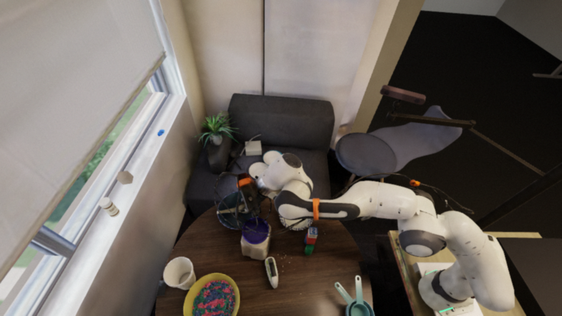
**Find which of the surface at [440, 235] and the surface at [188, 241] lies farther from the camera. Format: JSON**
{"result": "surface at [188, 241]"}

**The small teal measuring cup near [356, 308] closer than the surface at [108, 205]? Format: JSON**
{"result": true}

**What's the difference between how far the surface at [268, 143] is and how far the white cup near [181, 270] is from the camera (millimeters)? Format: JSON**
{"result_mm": 1335}

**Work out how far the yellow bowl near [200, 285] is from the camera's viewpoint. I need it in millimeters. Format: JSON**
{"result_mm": 818}

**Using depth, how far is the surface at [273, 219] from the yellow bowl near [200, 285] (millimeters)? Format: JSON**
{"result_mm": 371}

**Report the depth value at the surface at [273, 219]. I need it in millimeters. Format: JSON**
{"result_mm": 1041}

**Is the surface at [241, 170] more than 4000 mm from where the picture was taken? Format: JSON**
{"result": false}

